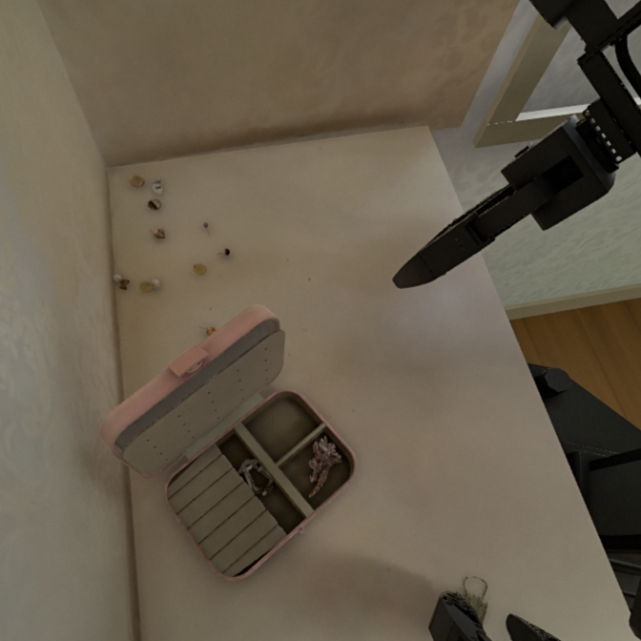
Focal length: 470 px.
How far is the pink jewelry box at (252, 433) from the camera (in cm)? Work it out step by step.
True span ~ 16.1 cm
Edges: (166, 505), (301, 394)
Span in the image = sqrt((301 - 166)**2 + (505 - 394)**2) = 175 px
Depth = focal length * true span / span in the image = 470 * 16.1 / 175 = 43.2 cm
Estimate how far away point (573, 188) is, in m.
0.312
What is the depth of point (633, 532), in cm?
66.4
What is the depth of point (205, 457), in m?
0.426
